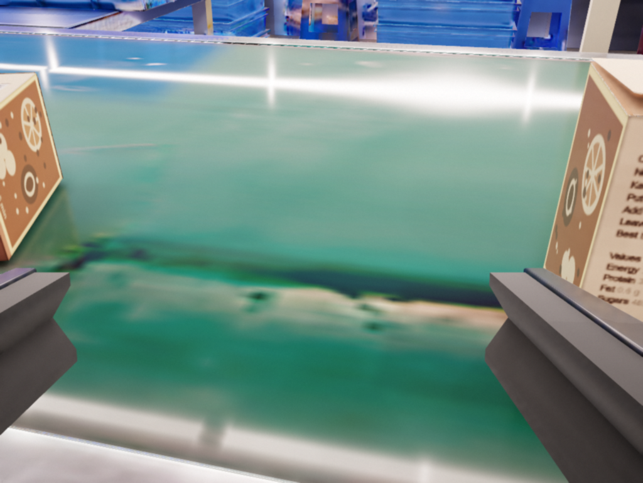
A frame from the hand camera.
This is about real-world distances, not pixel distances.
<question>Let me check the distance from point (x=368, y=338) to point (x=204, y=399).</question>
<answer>It's about 7.3 cm.</answer>
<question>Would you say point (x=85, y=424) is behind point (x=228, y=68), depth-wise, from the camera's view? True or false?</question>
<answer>false</answer>
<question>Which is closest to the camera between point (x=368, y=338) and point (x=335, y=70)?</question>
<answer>Point (x=368, y=338), it seems.</answer>
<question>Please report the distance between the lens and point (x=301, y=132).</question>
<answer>Approximately 46.4 cm.</answer>
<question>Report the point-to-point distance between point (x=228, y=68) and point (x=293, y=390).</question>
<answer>Looks like 49.8 cm.</answer>
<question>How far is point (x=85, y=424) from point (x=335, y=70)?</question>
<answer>About 50.8 cm apart.</answer>
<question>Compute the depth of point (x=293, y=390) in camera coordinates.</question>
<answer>I'd say 21.9 cm.</answer>
